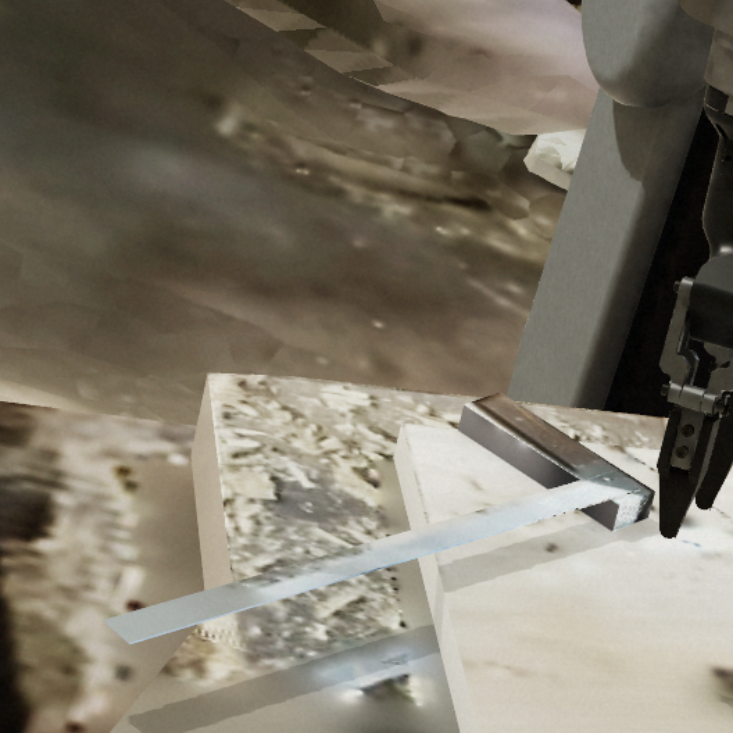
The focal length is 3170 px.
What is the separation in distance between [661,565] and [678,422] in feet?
0.457

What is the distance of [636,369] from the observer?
197.7cm

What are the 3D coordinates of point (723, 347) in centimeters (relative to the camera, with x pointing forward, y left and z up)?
(139.4, -15.8, 0.8)

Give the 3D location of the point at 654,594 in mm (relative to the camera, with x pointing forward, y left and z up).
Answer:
(1487, -135, -107)

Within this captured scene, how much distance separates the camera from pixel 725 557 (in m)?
1.532

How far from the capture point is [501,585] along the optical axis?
4.815 feet

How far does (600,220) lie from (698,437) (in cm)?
59.5

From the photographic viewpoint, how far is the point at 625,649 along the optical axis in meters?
1.440

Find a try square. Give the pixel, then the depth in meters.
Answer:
[617,507], 1.524 meters

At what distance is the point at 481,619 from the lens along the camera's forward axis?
1437 millimetres

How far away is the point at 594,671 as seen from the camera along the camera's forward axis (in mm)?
1419

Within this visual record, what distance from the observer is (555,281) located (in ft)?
6.699

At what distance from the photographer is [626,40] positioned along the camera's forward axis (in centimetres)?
185.8
